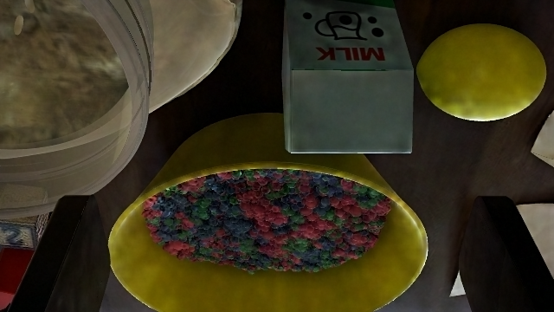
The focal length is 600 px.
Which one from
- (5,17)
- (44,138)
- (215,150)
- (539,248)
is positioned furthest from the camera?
(539,248)

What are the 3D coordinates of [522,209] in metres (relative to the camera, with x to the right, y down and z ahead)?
(0.166, 0.036, 0.404)

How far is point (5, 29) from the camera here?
149 mm

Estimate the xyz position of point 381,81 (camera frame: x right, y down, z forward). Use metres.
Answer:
(0.043, -0.030, 0.244)

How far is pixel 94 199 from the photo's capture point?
0.118 metres

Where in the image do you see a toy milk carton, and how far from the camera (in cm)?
[322, 80], 24.3 cm

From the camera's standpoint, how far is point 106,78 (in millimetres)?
165

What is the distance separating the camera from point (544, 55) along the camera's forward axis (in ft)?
1.018

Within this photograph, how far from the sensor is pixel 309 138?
24.6 centimetres

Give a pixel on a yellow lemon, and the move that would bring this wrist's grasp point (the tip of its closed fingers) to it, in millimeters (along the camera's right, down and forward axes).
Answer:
(461, 87), offset (81, -40, 139)

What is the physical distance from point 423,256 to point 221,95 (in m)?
0.142

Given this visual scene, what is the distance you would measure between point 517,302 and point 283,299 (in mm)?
317

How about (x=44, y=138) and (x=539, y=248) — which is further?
(x=539, y=248)

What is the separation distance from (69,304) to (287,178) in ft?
0.749

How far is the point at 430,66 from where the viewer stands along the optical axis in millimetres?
276

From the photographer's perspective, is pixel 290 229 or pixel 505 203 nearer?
pixel 505 203

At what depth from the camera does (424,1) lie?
0.284 metres

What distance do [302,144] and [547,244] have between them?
0.283 m

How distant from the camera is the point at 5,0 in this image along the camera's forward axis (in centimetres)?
14.3
